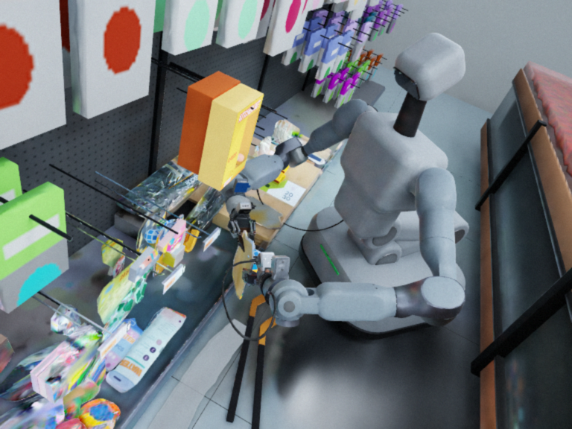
Looking at the colourful packet located at (98,412) and the white toy card pack located at (147,347), what sits nearer the lens is the colourful packet.
Looking at the hanging pack located at (173,244) and the flat grey sheet located at (221,351), what sits nearer the lens is the hanging pack.
Looking at the brown cardboard box located at (264,238) and pixel (255,109), what sits nearer the lens is pixel (255,109).
Looking at pixel (431,249) and pixel (339,267), what sits nearer the lens is pixel (431,249).
Looking at pixel (392,269) and pixel (349,91), what sits nearer the lens is pixel (392,269).
Looking at pixel (86,17) and pixel (16,332), what sits nearer the lens is pixel (86,17).
